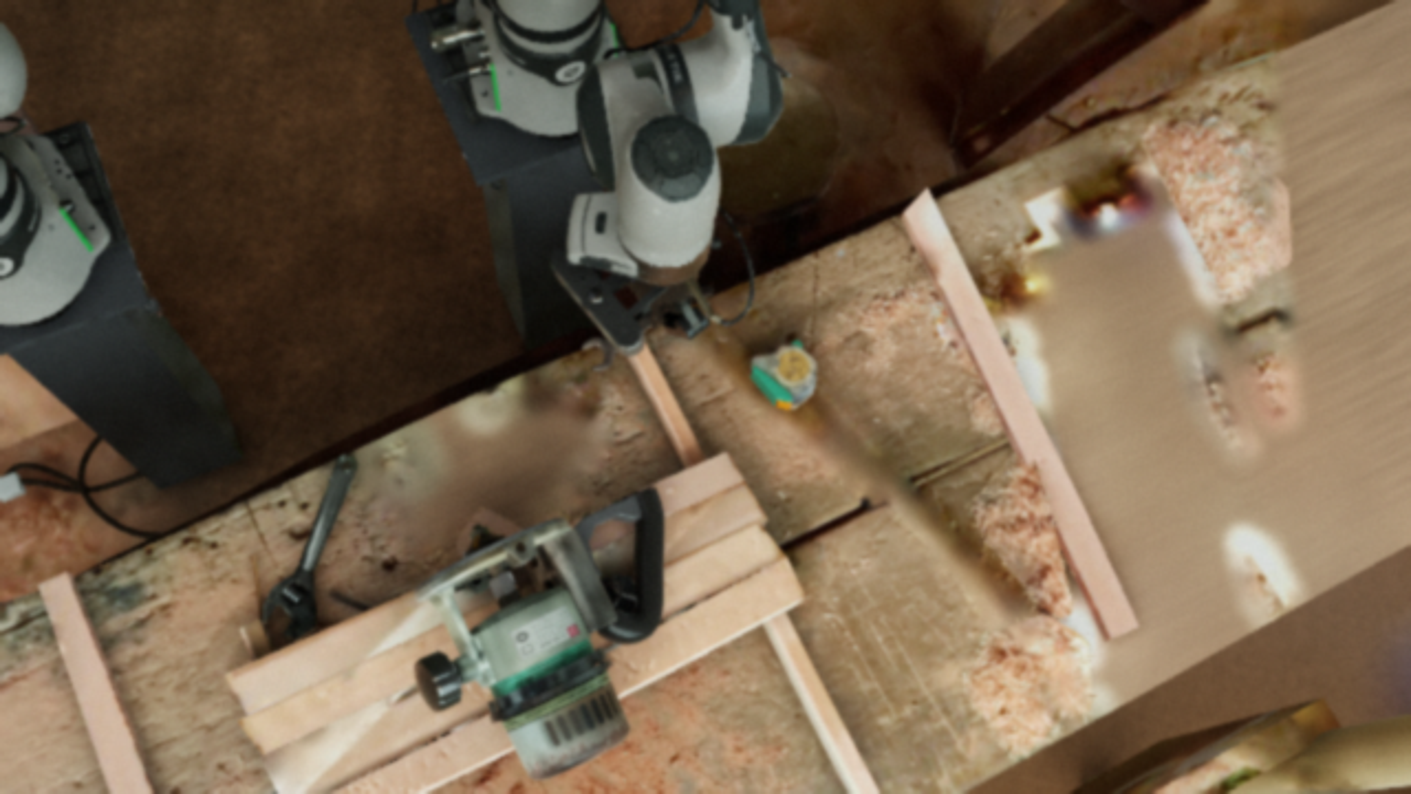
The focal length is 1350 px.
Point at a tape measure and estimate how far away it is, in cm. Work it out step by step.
Location: (785, 371)
Edges: (768, 353), (808, 399)
Apparent size = √((808 - 768)² + (399 - 353)²) = 61 px
Real size ≈ 6.6 cm
Depth = focal length × real size / apparent size = 1350 × 6.6 / 61 = 146.1 cm
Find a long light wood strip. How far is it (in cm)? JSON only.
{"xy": [799, 667], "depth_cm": 136.3}
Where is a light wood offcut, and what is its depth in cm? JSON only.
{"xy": [724, 620], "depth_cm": 134.1}
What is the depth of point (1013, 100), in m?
2.22
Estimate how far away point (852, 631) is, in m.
1.41
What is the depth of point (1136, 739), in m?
2.09
